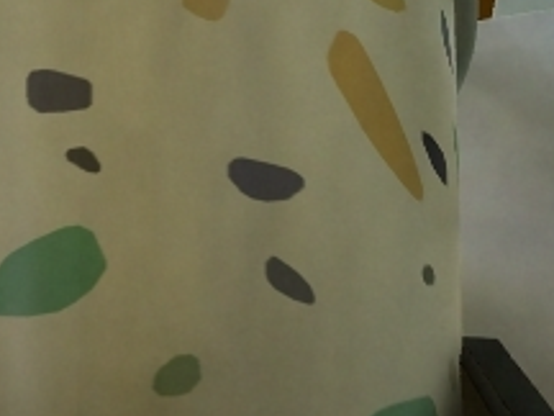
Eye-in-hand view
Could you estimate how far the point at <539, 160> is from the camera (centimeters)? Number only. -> 29.0
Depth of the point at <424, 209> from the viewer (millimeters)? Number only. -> 163
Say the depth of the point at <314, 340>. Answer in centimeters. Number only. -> 14.0
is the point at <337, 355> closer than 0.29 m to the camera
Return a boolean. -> true
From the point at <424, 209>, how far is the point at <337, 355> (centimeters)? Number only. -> 2.8
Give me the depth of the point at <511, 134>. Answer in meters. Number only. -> 0.295
